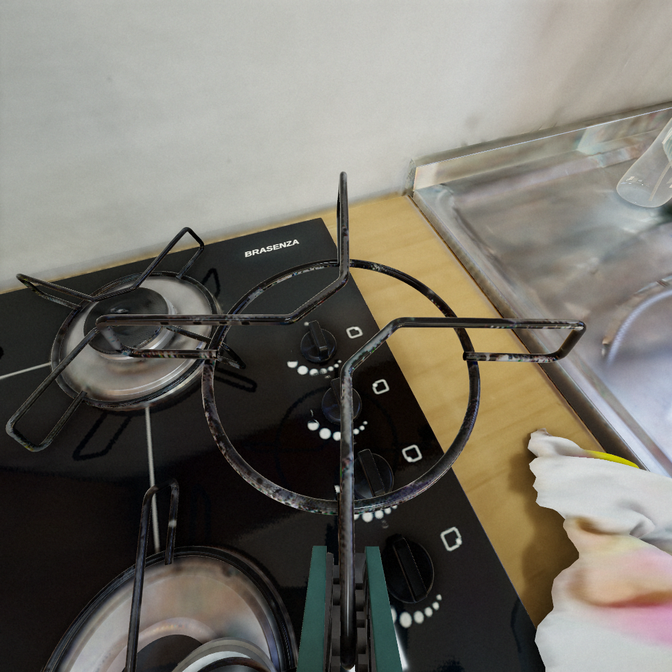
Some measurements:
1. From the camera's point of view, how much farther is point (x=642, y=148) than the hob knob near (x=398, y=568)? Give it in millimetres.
approximately 260 mm
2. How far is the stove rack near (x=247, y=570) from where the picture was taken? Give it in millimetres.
approximately 186 mm
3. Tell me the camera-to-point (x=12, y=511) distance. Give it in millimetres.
approximately 214 mm
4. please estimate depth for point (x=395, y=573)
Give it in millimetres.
approximately 192 mm
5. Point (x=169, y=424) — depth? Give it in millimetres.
approximately 245 mm
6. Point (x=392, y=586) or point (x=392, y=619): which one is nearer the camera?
point (x=392, y=619)
